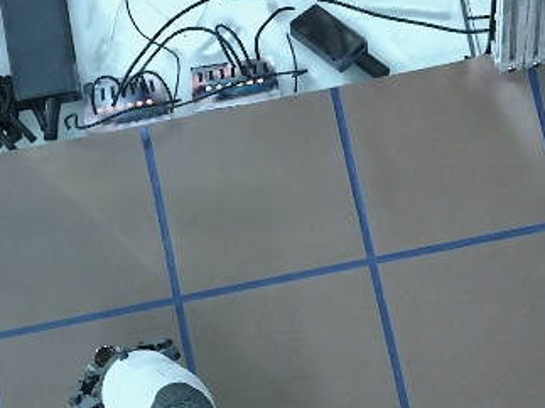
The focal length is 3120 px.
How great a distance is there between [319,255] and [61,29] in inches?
18.76

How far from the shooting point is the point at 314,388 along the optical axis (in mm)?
3751

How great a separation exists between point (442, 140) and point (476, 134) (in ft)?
0.140

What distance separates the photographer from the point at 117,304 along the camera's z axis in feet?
12.486

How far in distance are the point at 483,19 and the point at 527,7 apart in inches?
10.56

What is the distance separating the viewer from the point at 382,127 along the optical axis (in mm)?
3881

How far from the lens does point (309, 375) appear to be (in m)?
3.758

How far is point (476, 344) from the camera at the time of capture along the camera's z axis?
3.763 meters

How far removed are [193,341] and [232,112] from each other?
30.8cm

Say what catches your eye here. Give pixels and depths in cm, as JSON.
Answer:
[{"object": "adapter", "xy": [339, 37], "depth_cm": 398.7}, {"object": "power brick", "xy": [54, 58], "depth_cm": 399.4}]

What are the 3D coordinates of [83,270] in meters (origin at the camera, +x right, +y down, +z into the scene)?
(-0.232, 0.082, 3.825)

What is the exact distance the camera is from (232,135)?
388.6cm

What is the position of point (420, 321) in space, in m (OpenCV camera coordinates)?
(0.180, 0.142, 3.778)

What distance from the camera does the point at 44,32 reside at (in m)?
4.009

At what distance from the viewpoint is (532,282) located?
3791mm
